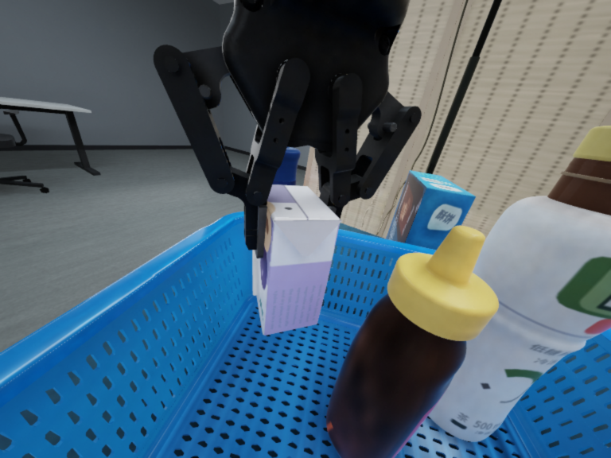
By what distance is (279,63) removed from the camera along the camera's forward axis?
91mm

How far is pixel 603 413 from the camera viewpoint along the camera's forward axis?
142 millimetres

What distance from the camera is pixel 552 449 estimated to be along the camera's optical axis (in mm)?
156

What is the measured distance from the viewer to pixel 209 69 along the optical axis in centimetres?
8.9

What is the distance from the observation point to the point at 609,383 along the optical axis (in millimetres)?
145

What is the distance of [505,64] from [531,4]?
138 millimetres

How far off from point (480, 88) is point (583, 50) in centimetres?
21.3

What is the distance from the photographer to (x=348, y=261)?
9.21 inches

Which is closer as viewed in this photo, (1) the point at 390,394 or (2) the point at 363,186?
(1) the point at 390,394

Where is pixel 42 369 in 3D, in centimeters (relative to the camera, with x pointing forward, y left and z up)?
(8.7, 11.0, -5.9)

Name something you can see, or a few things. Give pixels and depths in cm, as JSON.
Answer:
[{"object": "small box", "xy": [282, 279], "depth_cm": 12.5}, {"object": "lamp stand", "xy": [484, 33], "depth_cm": 49.9}, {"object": "blue basket", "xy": [119, 305], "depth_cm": 11.6}]

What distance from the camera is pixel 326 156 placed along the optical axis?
0.410ft

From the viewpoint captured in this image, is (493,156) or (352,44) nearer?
(352,44)

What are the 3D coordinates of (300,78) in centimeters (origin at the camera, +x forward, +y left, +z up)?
(8.8, 0.2, 6.4)

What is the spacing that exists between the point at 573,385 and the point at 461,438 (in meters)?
0.095

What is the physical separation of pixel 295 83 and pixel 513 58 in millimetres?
953

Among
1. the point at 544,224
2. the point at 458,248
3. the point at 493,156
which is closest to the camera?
the point at 458,248

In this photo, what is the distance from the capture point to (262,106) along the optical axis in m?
0.096
